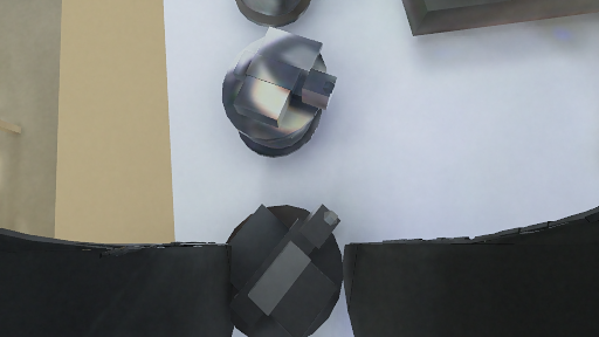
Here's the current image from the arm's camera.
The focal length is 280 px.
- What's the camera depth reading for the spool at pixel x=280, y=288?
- Around 6.4 centimeters.
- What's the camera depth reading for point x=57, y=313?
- Around 2.2 centimeters.
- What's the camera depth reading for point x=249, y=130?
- Around 8.1 centimeters.
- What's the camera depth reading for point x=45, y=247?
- Around 2.1 centimeters.
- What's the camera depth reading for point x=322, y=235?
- Around 6.5 centimeters.
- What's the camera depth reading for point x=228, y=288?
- Around 6.8 centimeters.
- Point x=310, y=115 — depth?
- Around 8.2 centimeters.
